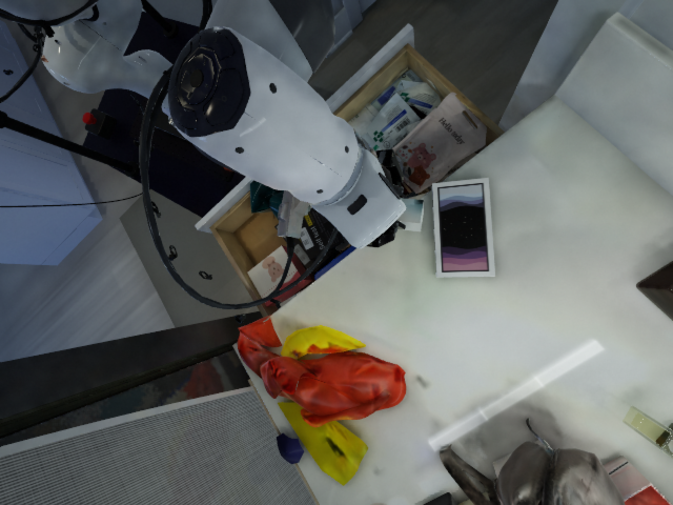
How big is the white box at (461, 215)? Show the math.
Actual size: about 17.6 cm
Edges: (460, 180), (465, 276)
Size in pixels = sqrt((465 - 460)^2 + (276 - 180)^2) = 96 px
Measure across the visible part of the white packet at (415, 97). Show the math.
Actual size: about 6.8 cm
Edges: (412, 106), (423, 82)
Size in pixels = sqrt((423 - 412)^2 + (106 - 82)^2) = 26 px
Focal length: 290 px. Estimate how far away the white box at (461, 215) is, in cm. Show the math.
Distance from the camera = focal length * actual size / size in pixels = 290 * 17.6 / 96 = 53.2 cm
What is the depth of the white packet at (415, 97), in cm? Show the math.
Distance from the camera = focal length * actual size / size in pixels = 290 * 6.8 / 26 = 75.8 cm
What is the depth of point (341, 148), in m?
0.246
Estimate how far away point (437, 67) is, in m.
1.514
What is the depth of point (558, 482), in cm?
35.8
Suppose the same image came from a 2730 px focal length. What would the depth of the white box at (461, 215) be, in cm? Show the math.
Distance from the camera = focal length * actual size / size in pixels = 2730 * 17.6 / 96 = 500.5 cm
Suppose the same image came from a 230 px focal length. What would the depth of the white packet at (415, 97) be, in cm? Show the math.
Distance from the camera = focal length * actual size / size in pixels = 230 * 6.8 / 26 = 60.2 cm
